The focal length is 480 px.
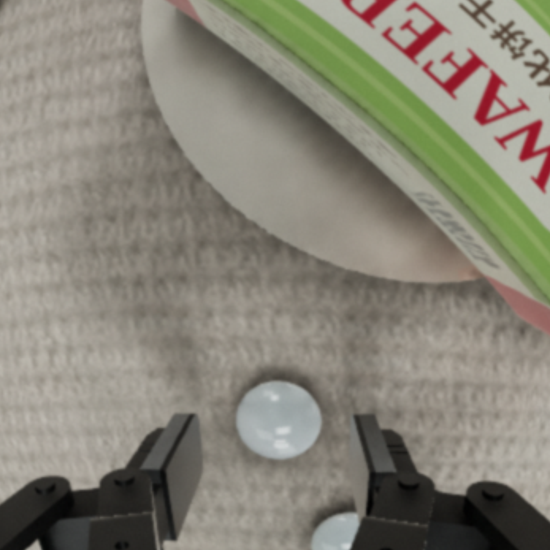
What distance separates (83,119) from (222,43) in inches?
2.15

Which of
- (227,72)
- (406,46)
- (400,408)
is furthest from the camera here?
(400,408)

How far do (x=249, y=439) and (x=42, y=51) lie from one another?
16.1cm

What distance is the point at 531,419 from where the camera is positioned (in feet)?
0.520

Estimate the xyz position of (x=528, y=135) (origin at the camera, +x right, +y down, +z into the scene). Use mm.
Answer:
(52, -31, 87)

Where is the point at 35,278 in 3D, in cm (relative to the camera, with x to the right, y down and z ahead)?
(-8.8, -0.1, 16.1)

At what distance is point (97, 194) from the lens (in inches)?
6.14

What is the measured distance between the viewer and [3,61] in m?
0.151

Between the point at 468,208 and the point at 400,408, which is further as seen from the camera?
the point at 400,408

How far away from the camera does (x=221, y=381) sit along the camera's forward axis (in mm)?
162

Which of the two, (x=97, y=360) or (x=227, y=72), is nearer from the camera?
(x=227, y=72)

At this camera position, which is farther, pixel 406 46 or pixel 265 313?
pixel 265 313

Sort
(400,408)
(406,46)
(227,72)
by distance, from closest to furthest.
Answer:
(406,46)
(227,72)
(400,408)

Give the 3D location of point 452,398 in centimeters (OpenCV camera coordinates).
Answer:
(6.4, 4.3, 15.9)

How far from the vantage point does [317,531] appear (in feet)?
0.529

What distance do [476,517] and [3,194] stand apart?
18.1cm

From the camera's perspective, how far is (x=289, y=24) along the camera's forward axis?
8.7cm

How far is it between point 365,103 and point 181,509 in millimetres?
108

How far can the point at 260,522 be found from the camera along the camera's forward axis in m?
0.170

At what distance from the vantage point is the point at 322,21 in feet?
0.285

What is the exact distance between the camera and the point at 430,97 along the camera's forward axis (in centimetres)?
8.8
